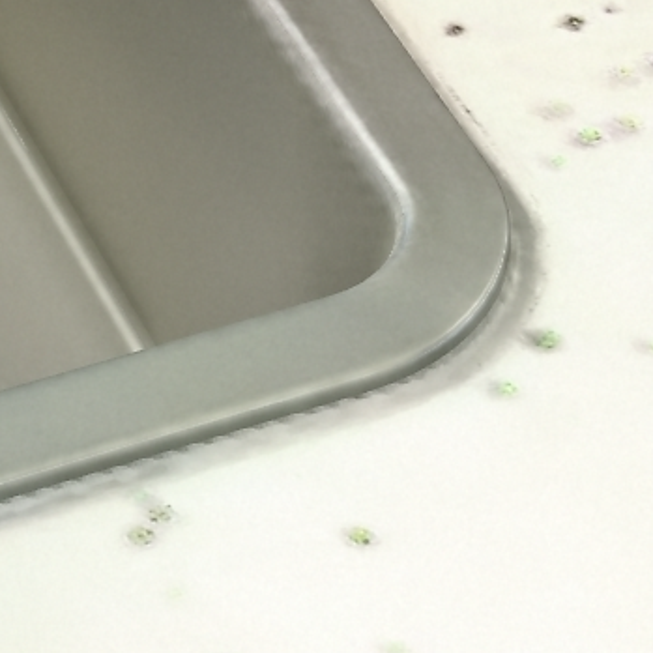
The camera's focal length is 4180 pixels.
Measured in 3D, the distance from pixel [2, 210] to pixel [594, 232] is 12.7 cm.
The distance from pixel [42, 113] to pixel [34, 287] is 2.8 cm.
Looking at pixel [34, 287] and pixel [594, 232], the one further back is pixel [34, 287].
Between pixel [2, 210] and pixel [380, 169], the nearer to the camera turns out to be pixel [380, 169].
Of pixel [238, 283] and pixel [262, 388], the one nearer the lens is pixel [262, 388].
Pixel [42, 113] sits 58.1 cm from the camera.
